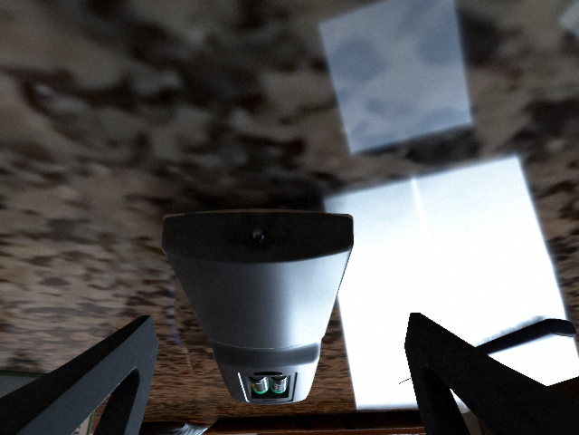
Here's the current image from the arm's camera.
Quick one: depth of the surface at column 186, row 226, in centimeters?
9.0

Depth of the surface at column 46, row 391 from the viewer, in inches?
2.7

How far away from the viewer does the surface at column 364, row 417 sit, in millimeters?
598

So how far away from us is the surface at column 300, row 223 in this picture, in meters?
0.091

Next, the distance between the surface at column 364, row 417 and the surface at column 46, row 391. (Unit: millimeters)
625

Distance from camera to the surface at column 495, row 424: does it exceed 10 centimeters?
No.

